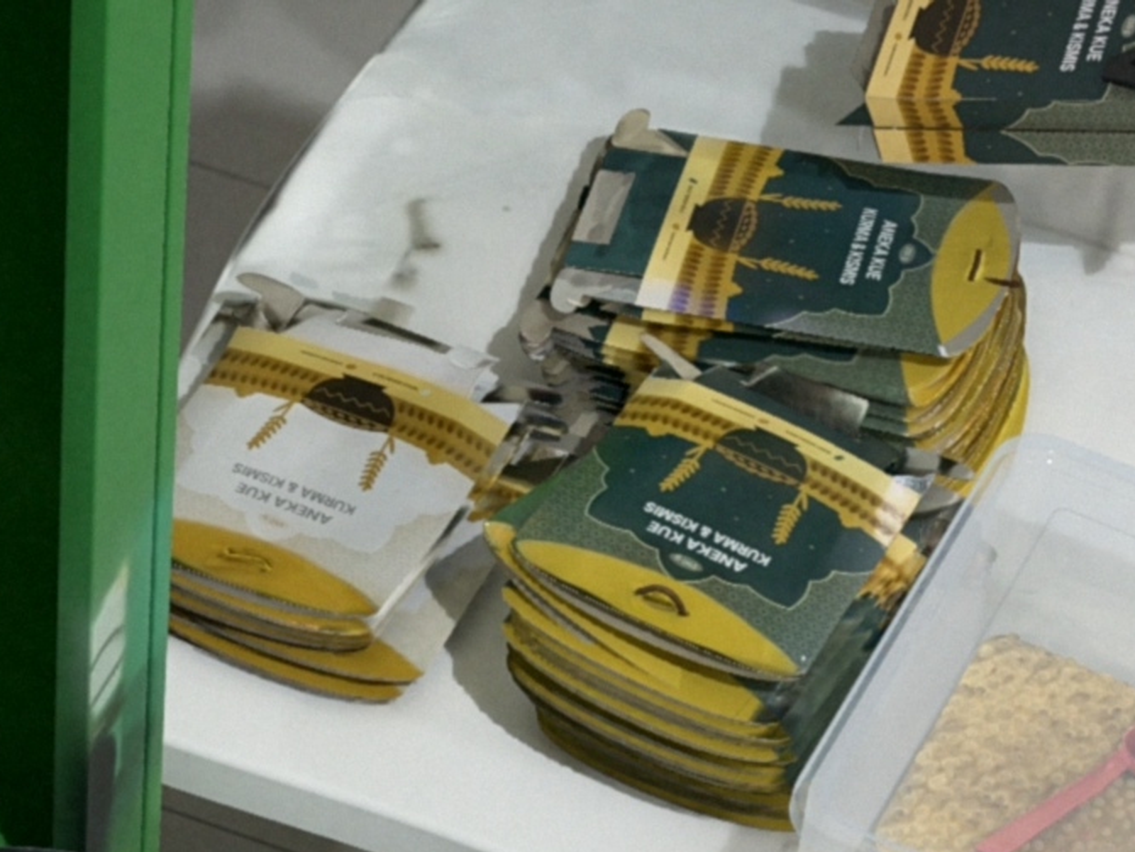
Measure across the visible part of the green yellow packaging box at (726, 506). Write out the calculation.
Real size ~ 15.4 cm
Edges: (606, 432), (860, 589)
Size in the image = sqrt((860 - 606)**2 + (589 - 432)**2) = 299 px
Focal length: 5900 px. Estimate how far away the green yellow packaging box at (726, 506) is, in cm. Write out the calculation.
Distance = focal length * real size / size in the image = 5900 * 15.4 / 299 = 303.9 cm
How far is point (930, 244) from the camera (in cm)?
308.7
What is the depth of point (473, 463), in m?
3.010
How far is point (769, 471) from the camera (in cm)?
292.4
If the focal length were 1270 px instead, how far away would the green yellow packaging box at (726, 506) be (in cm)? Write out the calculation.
Distance = focal length * real size / size in the image = 1270 * 15.4 / 299 = 65.4 cm
